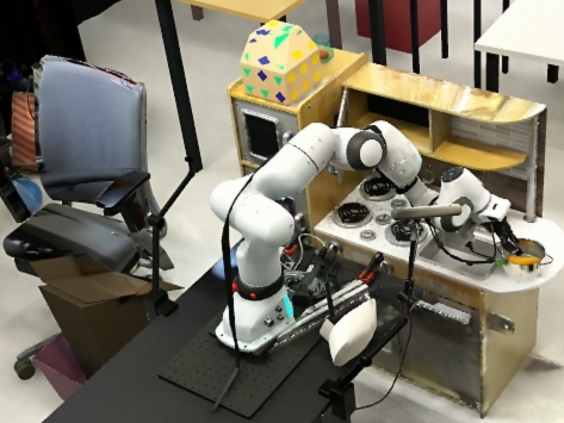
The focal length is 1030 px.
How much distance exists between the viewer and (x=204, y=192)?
15.001ft

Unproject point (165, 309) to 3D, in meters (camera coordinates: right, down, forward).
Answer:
(-0.325, 0.272, 2.867)

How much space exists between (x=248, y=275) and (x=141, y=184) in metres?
0.839

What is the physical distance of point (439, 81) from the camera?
3177 mm

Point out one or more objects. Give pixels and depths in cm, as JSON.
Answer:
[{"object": "beige faceted block", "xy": [283, 67], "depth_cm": 305.8}]

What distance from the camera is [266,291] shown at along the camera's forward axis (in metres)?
2.633

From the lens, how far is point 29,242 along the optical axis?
139.10 inches

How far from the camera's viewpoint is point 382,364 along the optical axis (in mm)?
3531

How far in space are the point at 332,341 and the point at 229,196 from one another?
0.443 metres

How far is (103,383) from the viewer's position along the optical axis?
269.2 cm

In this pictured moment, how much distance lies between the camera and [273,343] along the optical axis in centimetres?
267.4

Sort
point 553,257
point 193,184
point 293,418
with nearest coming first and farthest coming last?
point 293,418 → point 553,257 → point 193,184

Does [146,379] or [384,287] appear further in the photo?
[384,287]

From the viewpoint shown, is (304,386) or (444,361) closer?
(304,386)

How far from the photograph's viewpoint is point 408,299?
2.526 metres

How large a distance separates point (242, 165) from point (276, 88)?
37.9 cm

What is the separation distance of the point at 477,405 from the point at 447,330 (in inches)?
12.01

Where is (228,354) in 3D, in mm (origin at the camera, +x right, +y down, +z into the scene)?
(-141, 376, 2706)
